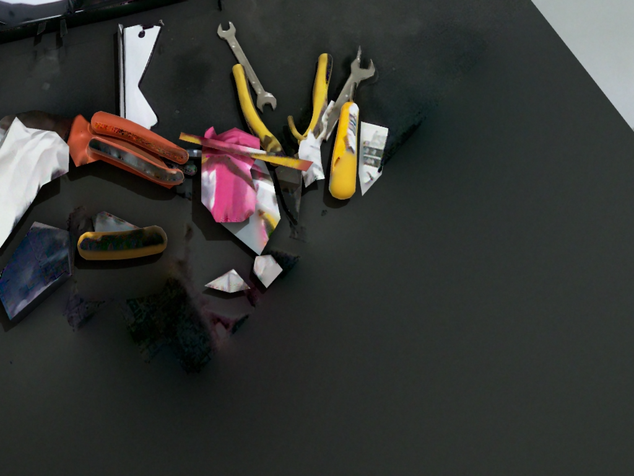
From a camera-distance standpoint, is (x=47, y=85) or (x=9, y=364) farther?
(x=47, y=85)

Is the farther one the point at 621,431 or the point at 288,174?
the point at 288,174

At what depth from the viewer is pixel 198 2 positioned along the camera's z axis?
3.332 ft

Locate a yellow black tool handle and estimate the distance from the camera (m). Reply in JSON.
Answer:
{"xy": [129, 249], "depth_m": 0.916}

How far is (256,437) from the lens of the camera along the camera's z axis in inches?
35.07

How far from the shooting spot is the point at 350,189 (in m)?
0.925

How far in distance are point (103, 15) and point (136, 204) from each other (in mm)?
228

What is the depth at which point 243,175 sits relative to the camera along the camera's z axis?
3.026ft

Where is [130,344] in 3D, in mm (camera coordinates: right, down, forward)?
(-194, 111, 921)

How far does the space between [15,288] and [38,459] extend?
176 millimetres

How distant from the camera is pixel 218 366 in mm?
910

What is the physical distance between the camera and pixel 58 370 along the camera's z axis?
0.918 meters

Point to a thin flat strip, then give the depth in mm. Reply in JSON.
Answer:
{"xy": [276, 158], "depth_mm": 915}

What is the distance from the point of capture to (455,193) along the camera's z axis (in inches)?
37.12

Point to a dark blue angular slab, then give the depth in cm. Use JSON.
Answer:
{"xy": [37, 255], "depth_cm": 92.7}

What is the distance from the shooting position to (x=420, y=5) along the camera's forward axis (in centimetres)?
100.0

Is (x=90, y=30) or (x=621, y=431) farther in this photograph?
(x=90, y=30)

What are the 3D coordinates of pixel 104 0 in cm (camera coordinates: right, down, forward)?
(-24.4, -27.2, 101.9)

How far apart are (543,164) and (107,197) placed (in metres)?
0.470

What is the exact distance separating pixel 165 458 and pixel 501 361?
0.352m
